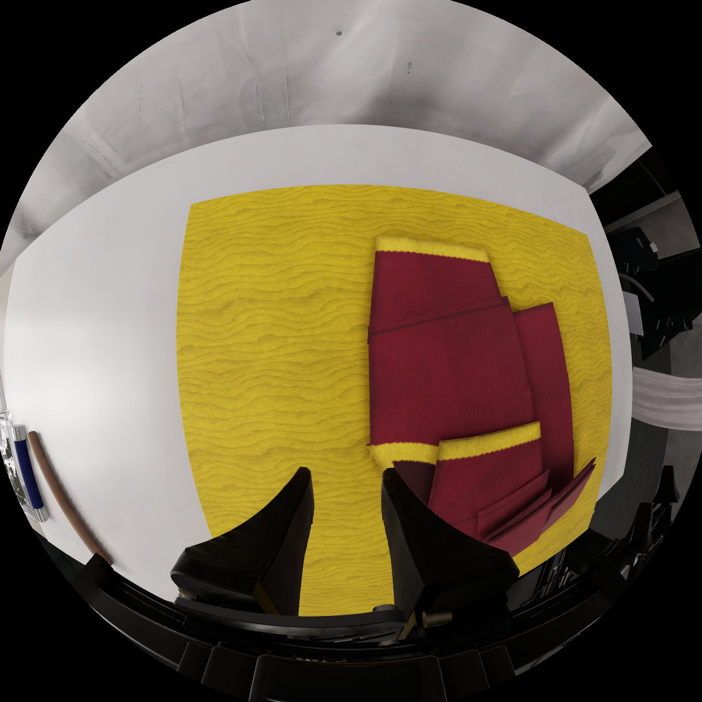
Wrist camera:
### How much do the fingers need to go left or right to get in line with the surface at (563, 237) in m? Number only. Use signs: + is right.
0.26

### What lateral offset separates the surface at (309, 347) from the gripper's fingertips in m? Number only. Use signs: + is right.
-0.03

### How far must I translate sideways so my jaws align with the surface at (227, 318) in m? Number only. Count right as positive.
-0.09

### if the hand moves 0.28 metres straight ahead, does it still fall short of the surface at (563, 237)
no

